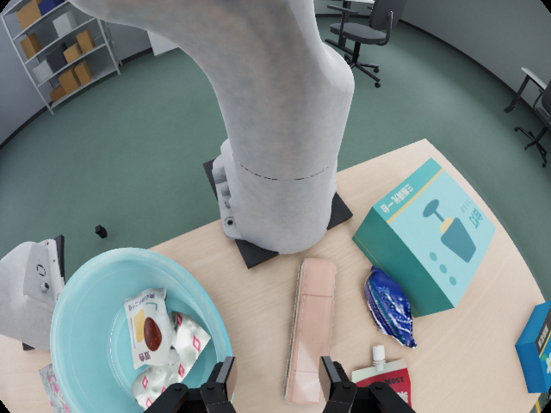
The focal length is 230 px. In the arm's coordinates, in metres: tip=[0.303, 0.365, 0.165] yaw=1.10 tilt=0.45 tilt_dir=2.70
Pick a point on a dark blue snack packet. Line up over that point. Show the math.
Dark blue snack packet: pixel (394, 318)
Going straight down, the gripper lands at: (278, 354)
Gap right in the picture ~ 0.142 m
Gap up in the picture ~ 0.032 m
Picture right, in the arm's axes = (cos(yaw), sin(yaw)) = (cos(1.10), sin(1.10)) = (0.454, 0.891)
Picture up, in the arm's axes = (-sin(yaw), cos(yaw)) = (-0.891, 0.454)
Move = gap right * picture right + gap up * picture up = 0.142 * (0.454, 0.891) + 0.032 * (-0.891, 0.454) = (0.036, 0.141) m
New position = tip + move = (0.303, 0.365) + (0.036, 0.141) = (0.339, 0.506) m
Distance to move = sqrt(0.036**2 + 0.141**2) = 0.146 m
Lined up before the move (within 0.02 m)? 0.146 >= 0.02, so no
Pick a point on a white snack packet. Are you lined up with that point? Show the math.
White snack packet: pixel (157, 352)
Going straight down, the gripper lands at: (278, 354)
Gap right in the picture ~ -0.146 m
Gap up in the picture ~ -0.009 m
Picture right, in the arm's axes = (cos(yaw), sin(yaw)) = (cos(1.10), sin(1.10)) = (0.454, 0.891)
Picture up, in the arm's axes = (-sin(yaw), cos(yaw)) = (-0.891, 0.454)
Move = gap right * picture right + gap up * picture up = -0.146 * (0.454, 0.891) + (-0.009) * (-0.891, 0.454) = (-0.058, -0.134) m
New position = tip + move = (0.303, 0.365) + (-0.058, -0.134) = (0.245, 0.231) m
Distance to move = sqrt((-0.058)**2 + (-0.134)**2) = 0.146 m
Lined up (within 0.02 m)? 0.146 >= 0.02, so no
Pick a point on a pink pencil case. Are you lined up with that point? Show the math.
Pink pencil case: pixel (315, 317)
Going straight down, the gripper lands at: (278, 354)
Gap right in the picture ~ 0.043 m
Gap up in the picture ~ 0.044 m
Picture right, in the arm's axes = (cos(yaw), sin(yaw)) = (cos(1.10), sin(1.10)) = (0.454, 0.891)
Picture up, in the arm's axes = (-sin(yaw), cos(yaw)) = (-0.891, 0.454)
Move = gap right * picture right + gap up * picture up = 0.043 * (0.454, 0.891) + 0.044 * (-0.891, 0.454) = (-0.020, 0.058) m
New position = tip + move = (0.303, 0.365) + (-0.020, 0.058) = (0.283, 0.423) m
Distance to move = sqrt((-0.020)**2 + 0.058**2) = 0.061 m
Lined up (within 0.02 m)? 0.061 >= 0.02, so no
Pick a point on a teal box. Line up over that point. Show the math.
Teal box: pixel (436, 259)
Going straight down, the gripper lands at: (278, 354)
Gap right in the picture ~ 0.174 m
Gap up in the picture ~ 0.085 m
Picture right, in the arm's axes = (cos(yaw), sin(yaw)) = (cos(1.10), sin(1.10)) = (0.454, 0.891)
Picture up, in the arm's axes = (-sin(yaw), cos(yaw)) = (-0.891, 0.454)
Move = gap right * picture right + gap up * picture up = 0.174 * (0.454, 0.891) + 0.085 * (-0.891, 0.454) = (0.003, 0.194) m
New position = tip + move = (0.303, 0.365) + (0.003, 0.194) = (0.306, 0.559) m
Distance to move = sqrt(0.003**2 + 0.194**2) = 0.194 m
Lined up before the move (within 0.02 m)? 0.194 >= 0.02, so no
